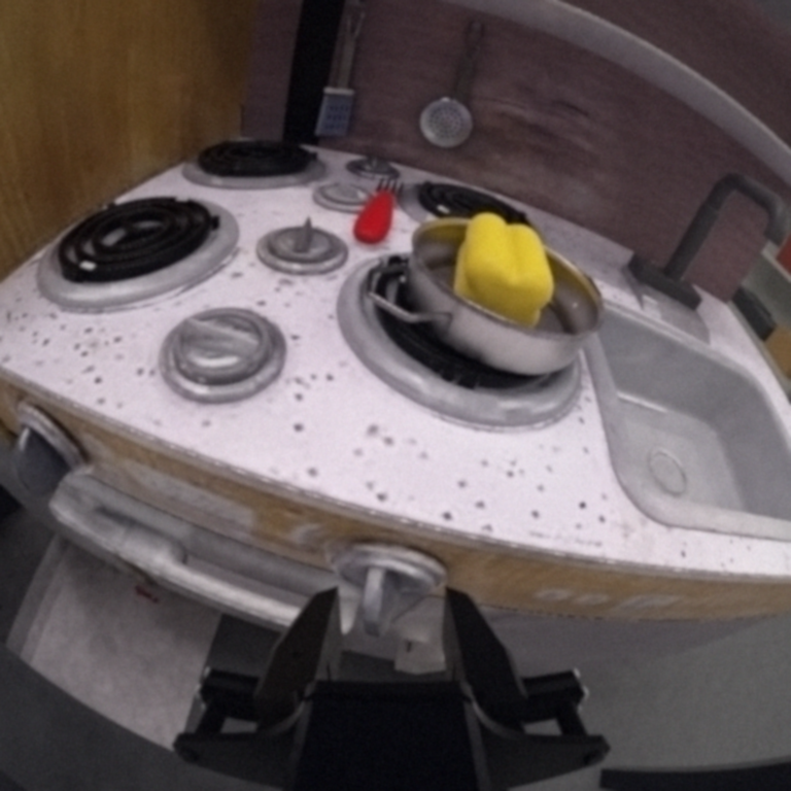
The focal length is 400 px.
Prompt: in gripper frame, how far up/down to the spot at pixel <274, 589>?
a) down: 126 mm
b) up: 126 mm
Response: a) down: 126 mm

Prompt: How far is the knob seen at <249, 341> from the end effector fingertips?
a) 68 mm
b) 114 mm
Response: b) 114 mm

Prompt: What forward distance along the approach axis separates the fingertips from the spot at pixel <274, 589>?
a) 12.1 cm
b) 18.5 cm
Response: b) 18.5 cm

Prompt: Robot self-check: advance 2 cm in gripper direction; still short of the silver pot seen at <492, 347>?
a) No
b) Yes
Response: b) Yes

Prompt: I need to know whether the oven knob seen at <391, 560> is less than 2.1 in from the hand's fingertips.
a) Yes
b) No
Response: a) Yes

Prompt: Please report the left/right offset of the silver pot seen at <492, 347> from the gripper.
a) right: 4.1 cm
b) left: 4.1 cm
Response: a) right: 4.1 cm

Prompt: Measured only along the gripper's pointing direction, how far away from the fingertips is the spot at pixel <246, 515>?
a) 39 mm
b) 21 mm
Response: a) 39 mm

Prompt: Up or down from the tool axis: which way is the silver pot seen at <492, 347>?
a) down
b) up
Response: b) up

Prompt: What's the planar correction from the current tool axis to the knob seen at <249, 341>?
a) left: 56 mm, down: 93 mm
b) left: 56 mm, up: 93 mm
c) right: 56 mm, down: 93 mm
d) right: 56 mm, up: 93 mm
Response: b) left: 56 mm, up: 93 mm

